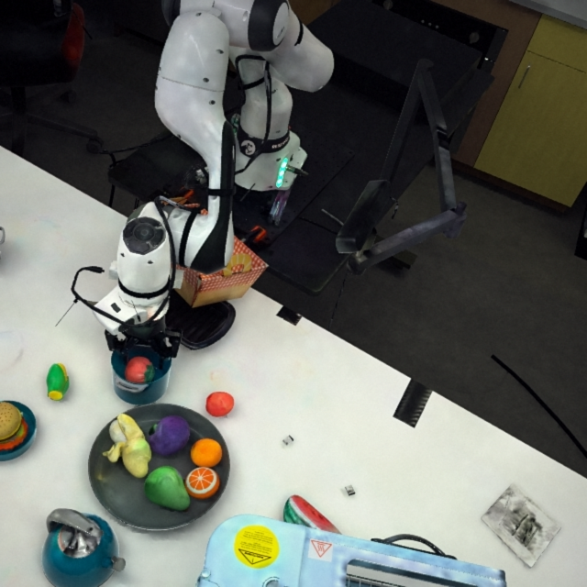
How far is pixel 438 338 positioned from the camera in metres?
2.744

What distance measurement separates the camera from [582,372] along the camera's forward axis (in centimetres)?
275.9

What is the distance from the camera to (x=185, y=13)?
118.5 centimetres

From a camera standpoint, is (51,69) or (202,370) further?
(51,69)

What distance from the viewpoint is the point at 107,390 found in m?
1.463

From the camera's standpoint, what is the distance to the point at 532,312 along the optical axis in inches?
115.09

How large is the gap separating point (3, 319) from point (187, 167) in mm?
598

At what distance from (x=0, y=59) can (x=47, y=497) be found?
5.810ft

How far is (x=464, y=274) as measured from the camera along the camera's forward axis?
9.832 feet

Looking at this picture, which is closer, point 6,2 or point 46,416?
point 46,416

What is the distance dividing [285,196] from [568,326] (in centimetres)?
157.6

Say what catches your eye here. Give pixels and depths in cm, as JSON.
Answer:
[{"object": "green toy food", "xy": [166, 485], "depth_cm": 128.4}, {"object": "purple toy food", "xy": [161, 433], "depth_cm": 135.3}, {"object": "flat whitish-gray square", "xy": [529, 531], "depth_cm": 141.5}, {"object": "blue kettle", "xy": [105, 554], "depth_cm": 119.6}, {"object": "yellow toy", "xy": [127, 431], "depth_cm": 133.1}, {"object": "toy corn cob", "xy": [56, 388], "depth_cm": 140.2}]

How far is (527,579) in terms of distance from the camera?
1.357m

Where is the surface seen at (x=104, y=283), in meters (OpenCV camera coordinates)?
(-0.413, -0.021, 1.638)

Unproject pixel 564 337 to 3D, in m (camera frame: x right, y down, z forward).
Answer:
(1.033, 0.166, 2.865)

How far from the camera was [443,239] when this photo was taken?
311.5 cm

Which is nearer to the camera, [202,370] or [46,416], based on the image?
[46,416]

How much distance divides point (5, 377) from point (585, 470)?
1879 mm
